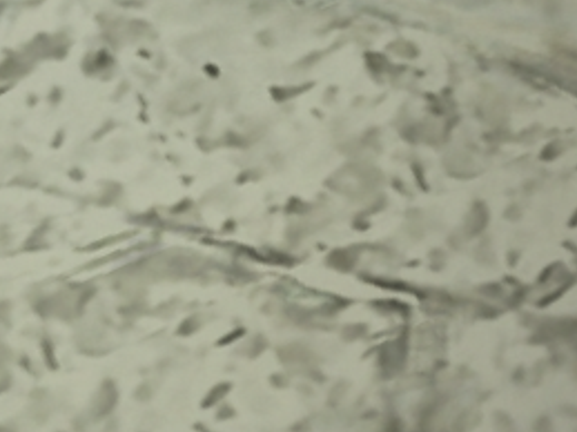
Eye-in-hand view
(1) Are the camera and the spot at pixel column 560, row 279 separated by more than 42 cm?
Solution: Nope
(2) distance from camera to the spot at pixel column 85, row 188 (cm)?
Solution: 20.6
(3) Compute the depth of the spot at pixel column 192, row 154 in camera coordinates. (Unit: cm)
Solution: 20.9
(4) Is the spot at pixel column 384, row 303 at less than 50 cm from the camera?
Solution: Yep
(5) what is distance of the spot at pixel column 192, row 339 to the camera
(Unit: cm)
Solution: 20.1
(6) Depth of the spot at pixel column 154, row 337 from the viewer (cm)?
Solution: 20.0
